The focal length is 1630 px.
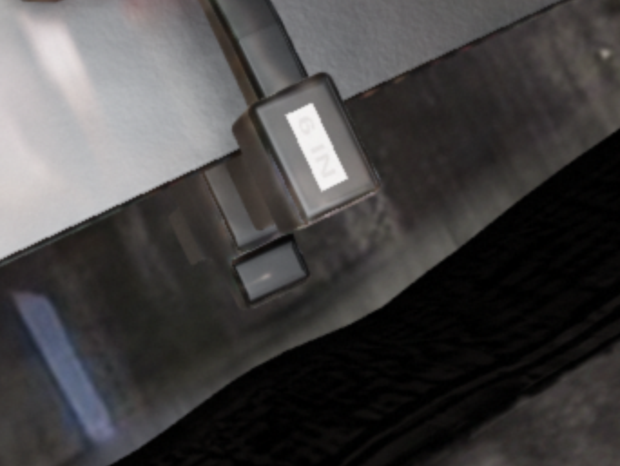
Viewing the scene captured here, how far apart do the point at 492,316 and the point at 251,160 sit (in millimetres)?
161

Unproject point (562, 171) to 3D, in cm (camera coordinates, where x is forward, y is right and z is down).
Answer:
(67.1, 10.2, -2.5)

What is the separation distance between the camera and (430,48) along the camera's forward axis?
36.8cm

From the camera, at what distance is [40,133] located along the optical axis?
1.154 ft

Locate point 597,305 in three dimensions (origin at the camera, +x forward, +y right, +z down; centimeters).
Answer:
(40.5, 7.0, 1.8)

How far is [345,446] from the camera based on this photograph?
1.312 feet

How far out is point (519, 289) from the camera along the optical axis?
0.494 m

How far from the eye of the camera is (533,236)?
22.54 inches

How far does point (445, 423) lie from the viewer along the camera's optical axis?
0.369 m

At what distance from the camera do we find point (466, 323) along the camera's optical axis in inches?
19.23

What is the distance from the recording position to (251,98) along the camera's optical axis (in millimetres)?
324

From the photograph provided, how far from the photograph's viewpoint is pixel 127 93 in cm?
35.6

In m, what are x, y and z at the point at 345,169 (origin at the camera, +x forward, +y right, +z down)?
(0.316, 0.007, -0.012)
